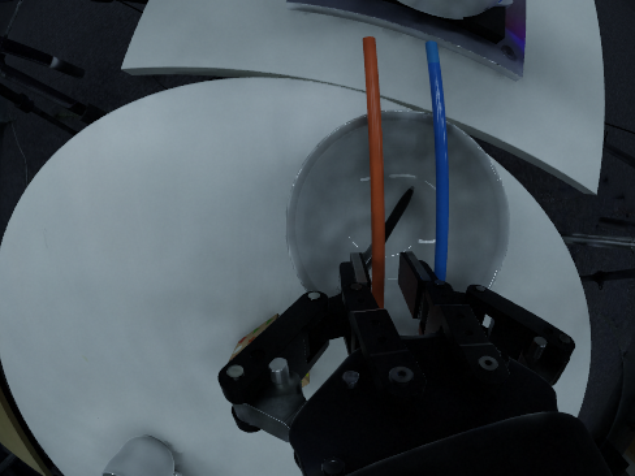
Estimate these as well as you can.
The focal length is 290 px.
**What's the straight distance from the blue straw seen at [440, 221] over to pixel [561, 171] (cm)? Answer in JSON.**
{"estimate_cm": 23.0}

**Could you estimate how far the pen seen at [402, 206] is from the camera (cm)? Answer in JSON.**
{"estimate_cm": 22.2}

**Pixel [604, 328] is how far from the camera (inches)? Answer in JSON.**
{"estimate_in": 41.5}

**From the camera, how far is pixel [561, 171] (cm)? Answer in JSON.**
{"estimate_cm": 24.5}

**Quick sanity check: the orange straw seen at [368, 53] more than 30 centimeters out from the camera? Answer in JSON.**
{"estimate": false}

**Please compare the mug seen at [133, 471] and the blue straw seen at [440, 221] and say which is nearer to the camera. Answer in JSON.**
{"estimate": "blue straw"}

